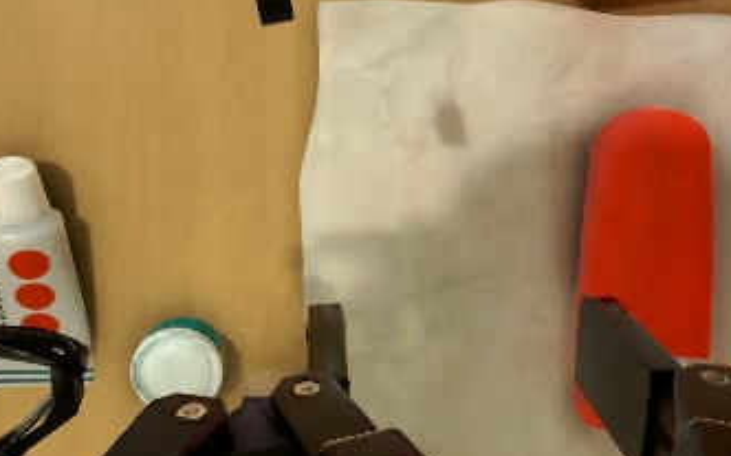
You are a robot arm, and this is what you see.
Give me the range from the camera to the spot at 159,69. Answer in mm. About 225 mm from the camera.
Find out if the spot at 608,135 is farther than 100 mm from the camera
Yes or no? Yes.
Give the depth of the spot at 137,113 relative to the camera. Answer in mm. Around 228 mm.
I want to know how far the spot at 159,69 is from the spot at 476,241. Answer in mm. Around 117 mm.
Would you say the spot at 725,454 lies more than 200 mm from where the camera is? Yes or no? No.
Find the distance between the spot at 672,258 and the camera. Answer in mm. I'd estimate 237 mm.
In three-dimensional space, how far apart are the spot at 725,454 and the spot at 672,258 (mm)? roughly 151 mm
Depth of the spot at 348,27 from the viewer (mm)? Its depth is about 224 mm.
